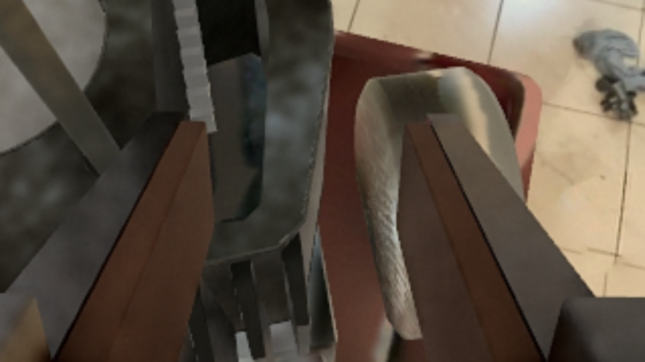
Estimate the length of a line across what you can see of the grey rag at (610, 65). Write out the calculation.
Physical size ≈ 19.2 cm
Endpoints: (581, 32), (640, 100)
Size in pixels = √((640 - 581)² + (100 - 32)²) = 90 px
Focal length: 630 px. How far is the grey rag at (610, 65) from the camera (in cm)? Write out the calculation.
Depth = focal length · physical size / size in pixels = 630 · 19.2 / 90 = 134.4 cm
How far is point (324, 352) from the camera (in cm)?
19.3
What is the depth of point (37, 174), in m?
0.12
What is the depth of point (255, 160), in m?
0.21
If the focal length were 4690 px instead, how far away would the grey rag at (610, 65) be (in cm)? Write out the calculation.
Depth = focal length · physical size / size in pixels = 4690 · 19.2 / 90 = 1000.5 cm
